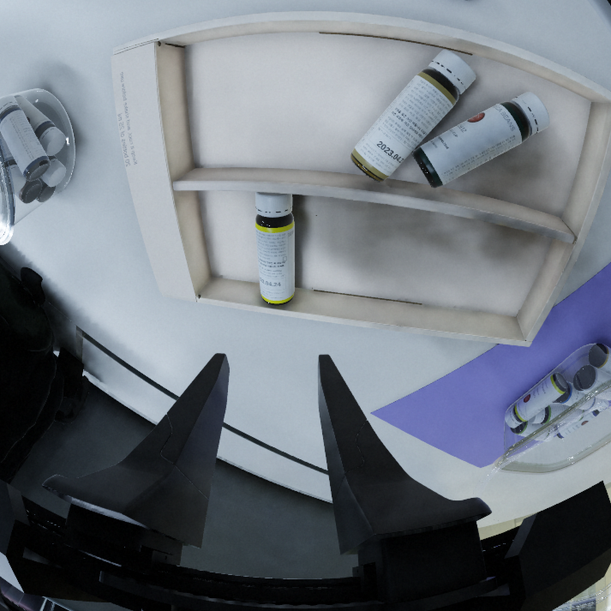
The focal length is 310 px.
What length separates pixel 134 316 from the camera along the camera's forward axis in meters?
0.294

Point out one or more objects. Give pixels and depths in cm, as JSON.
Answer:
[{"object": "small bottle", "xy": [277, 232], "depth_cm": 17.3}, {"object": "clear round tub", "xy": [32, 140], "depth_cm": 12.9}]

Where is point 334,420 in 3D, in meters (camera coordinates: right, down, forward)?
(0.009, 0.034, 0.086)

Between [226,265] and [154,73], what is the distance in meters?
0.144

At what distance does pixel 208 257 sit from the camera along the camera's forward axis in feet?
0.730

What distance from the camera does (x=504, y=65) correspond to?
103 mm

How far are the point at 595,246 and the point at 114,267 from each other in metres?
0.406

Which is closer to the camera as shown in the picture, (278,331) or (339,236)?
(339,236)

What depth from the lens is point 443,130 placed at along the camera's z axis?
0.449 ft

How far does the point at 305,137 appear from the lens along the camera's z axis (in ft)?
0.510

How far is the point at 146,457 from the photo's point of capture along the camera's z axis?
7.0cm

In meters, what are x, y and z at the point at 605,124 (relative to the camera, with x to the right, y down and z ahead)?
(0.163, -0.096, 0.088)

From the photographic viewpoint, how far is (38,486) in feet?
0.978

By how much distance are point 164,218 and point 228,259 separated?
0.195 ft

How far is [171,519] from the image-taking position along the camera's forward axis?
0.065 m

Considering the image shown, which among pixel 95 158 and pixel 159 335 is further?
pixel 159 335

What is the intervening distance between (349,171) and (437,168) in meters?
0.053
